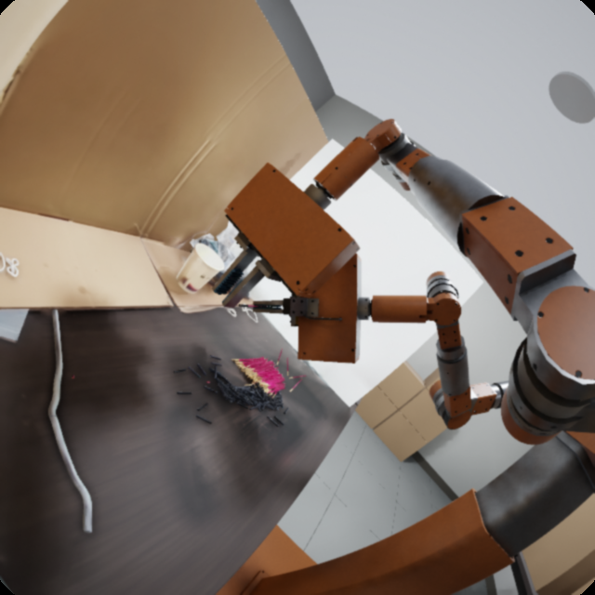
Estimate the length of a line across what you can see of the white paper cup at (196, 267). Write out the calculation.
True span ≈ 6.1 cm
Endpoints: (187, 259), (209, 280)
Span in pixels = √((209 - 187)² + (280 - 259)²) = 30 px
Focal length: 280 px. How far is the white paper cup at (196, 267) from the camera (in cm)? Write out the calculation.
Distance = focal length × true span / span in pixels = 280 × 6.1 / 30 = 56.9 cm
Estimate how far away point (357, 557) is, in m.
0.413
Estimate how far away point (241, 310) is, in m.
0.706
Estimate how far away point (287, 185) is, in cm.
32.2
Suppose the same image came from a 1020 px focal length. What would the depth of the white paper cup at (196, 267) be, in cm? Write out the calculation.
Distance = focal length × true span / span in pixels = 1020 × 6.1 / 30 = 207.4 cm
